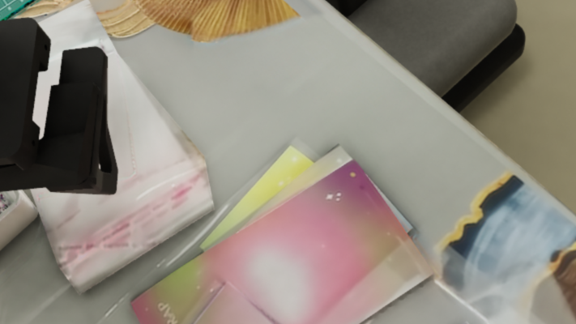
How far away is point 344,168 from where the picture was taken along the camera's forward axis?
458 millimetres

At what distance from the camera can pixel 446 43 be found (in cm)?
109.5

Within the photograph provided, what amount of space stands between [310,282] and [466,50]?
0.73 meters

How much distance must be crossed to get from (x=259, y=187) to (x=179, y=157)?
54mm

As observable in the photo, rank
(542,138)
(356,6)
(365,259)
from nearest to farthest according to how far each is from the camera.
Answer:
(365,259)
(356,6)
(542,138)

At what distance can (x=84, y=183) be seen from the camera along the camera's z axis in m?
0.34

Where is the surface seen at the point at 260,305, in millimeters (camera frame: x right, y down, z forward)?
(-15, 77, 438)

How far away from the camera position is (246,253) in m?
0.45

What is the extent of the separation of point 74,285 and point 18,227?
0.175ft

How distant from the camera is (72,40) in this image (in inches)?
21.23

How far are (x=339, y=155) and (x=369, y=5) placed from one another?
28.22 inches

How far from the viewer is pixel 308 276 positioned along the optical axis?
439mm

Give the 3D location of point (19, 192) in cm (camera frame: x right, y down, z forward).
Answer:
(-15.4, 1.7, 46.7)

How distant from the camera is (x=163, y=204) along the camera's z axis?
475mm

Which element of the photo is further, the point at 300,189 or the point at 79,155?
the point at 300,189

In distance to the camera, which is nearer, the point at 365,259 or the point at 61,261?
the point at 365,259

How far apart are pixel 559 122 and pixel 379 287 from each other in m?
0.89

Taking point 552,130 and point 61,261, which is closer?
point 61,261

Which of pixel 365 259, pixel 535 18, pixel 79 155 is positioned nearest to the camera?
pixel 79 155

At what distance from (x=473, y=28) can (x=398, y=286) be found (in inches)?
29.18

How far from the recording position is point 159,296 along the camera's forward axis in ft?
1.48

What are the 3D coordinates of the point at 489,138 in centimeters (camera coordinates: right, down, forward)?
(30.7, -3.6, 124.7)

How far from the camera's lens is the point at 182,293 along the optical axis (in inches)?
17.67
